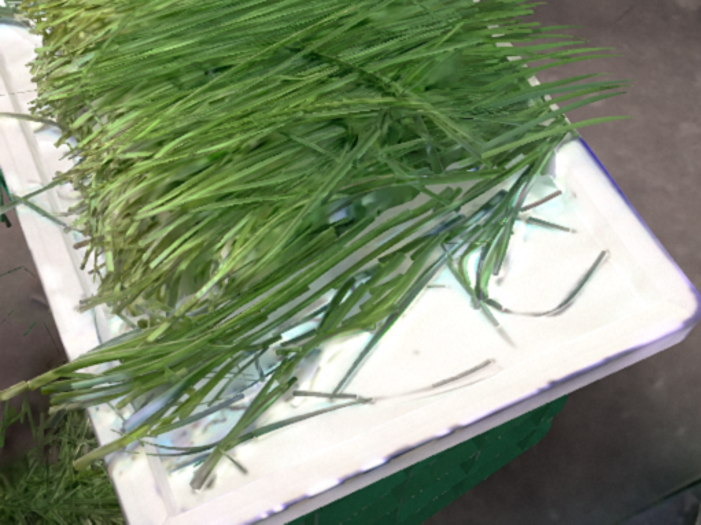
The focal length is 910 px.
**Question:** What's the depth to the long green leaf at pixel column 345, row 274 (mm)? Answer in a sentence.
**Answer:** From where the picture was taken, the long green leaf at pixel column 345, row 274 is about 707 millimeters away.

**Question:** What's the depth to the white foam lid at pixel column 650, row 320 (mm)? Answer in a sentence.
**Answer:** From where the picture was taken, the white foam lid at pixel column 650, row 320 is about 694 millimeters away.

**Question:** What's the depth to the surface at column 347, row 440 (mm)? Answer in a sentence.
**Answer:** From where the picture was taken, the surface at column 347, row 440 is about 637 millimeters away.

